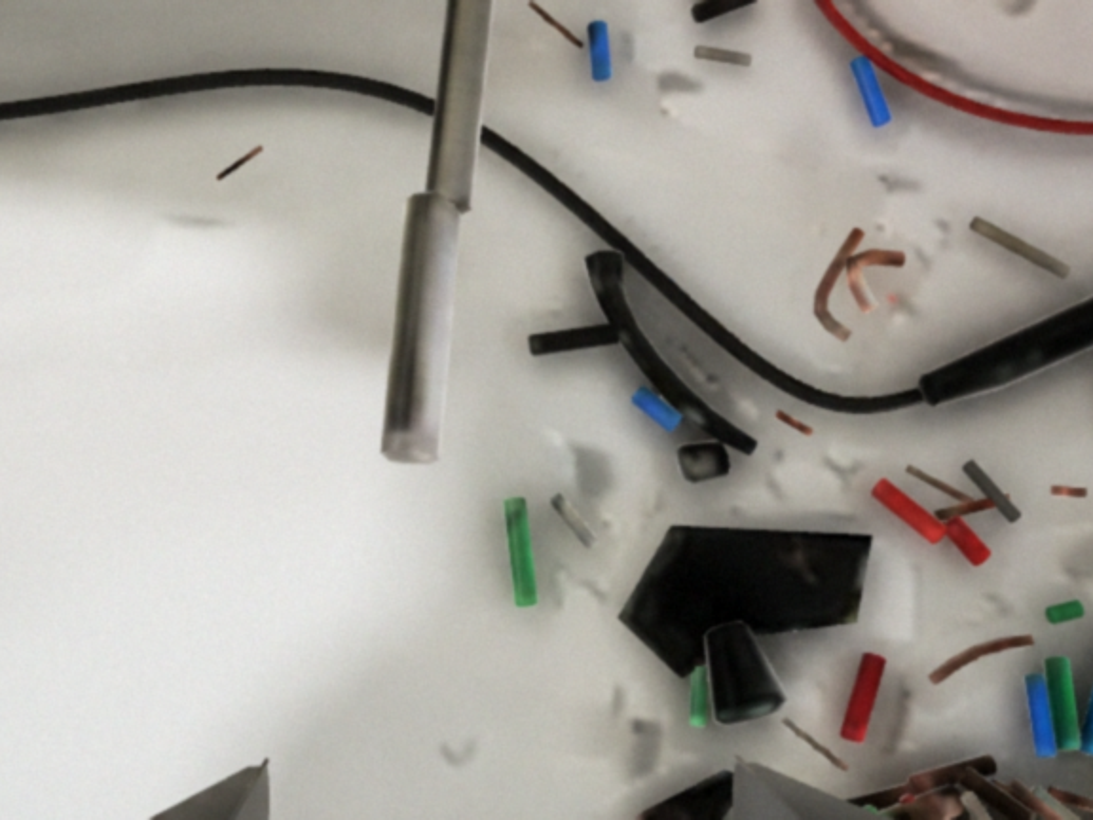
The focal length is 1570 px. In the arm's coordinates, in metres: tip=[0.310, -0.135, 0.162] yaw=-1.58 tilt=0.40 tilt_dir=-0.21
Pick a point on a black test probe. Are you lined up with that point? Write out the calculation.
Black test probe: pixel (955, 380)
Going straight down, the gripper lands at: (406, 785)
Error right in the image ≈ 0.100 m
Error up in the image ≈ 0.074 m
Image right, in the arm's axes = (cos(yaw), sin(yaw)) = (cos(-1.58), sin(-1.58)) = (-0.009, -1.000)
Image up, in the arm's axes = (-sin(yaw), cos(yaw)) = (1.000, -0.009)
Move = error right × image right + error up × image up = 0.100 × (-0.009, -1.000) + 0.074 × (1.000, -0.009) = (0.073, -0.101) m
Goal = tip + move = (0.310, -0.135) + (0.073, -0.101) = (0.383, -0.236) m
Distance to move = √(0.073² + (-0.101)²) = 0.125 m
Lined up (within 0.02 m)? 0.125 ≥ 0.02, so no
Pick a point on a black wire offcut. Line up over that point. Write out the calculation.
Black wire offcut: pixel (716, 426)
Going straight down, the gripper lands at: (406, 785)
Error right in the image ≈ 0.055 m
Error up in the image ≈ 0.065 m
Image right, in the arm's axes = (cos(yaw), sin(yaw)) = (cos(-1.58), sin(-1.58)) = (-0.009, -1.000)
Image up, in the arm's axes = (-sin(yaw), cos(yaw)) = (1.000, -0.009)
Move = error right × image right + error up × image up = 0.055 × (-0.009, -1.000) + 0.065 × (1.000, -0.009) = (0.065, -0.056) m
Goal = tip + move = (0.310, -0.135) + (0.065, -0.056) = (0.375, -0.191) m
Distance to move = √(0.065² + (-0.056)²) = 0.086 m
Lined up to begin with (within 0.02 m)? 0.086 ≥ 0.02, so no
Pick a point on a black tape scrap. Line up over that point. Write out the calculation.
Black tape scrap: pixel (767, 579)
Going straight down, the gripper lands at: (406, 785)
Error right in the image ≈ 0.064 m
Error up in the image ≈ 0.037 m
Image right, in the arm's axes = (cos(yaw), sin(yaw)) = (cos(-1.58), sin(-1.58)) = (-0.009, -1.000)
Image up, in the arm's axes = (-sin(yaw), cos(yaw)) = (1.000, -0.009)
Move = error right × image right + error up × image up = 0.064 × (-0.009, -1.000) + 0.037 × (1.000, -0.009) = (0.036, -0.064) m
Goal = tip + move = (0.310, -0.135) + (0.036, -0.064) = (0.346, -0.199) m
Distance to move = √(0.036² + (-0.064)²) = 0.073 m
Lined up to begin with (within 0.02 m)? 0.073 ≥ 0.02, so no
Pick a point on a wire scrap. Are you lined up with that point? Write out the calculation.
Wire scrap: pixel (1038, 714)
Going straight down, the gripper lands at: (406, 785)
Error right in the image ≈ 0.113 m
Error up in the image ≈ 0.013 m
Image right, in the arm's axes = (cos(yaw), sin(yaw)) = (cos(-1.58), sin(-1.58)) = (-0.009, -1.000)
Image up, in the arm's axes = (-sin(yaw), cos(yaw)) = (1.000, -0.009)
Move = error right × image right + error up × image up = 0.113 × (-0.009, -1.000) + 0.013 × (1.000, -0.009) = (0.012, -0.113) m
Goal = tip + move = (0.310, -0.135) + (0.012, -0.113) = (0.322, -0.248) m
Distance to move = √(0.012² + (-0.113)²) = 0.114 m
Lined up (within 0.02 m)? 0.114 ≥ 0.02, so no
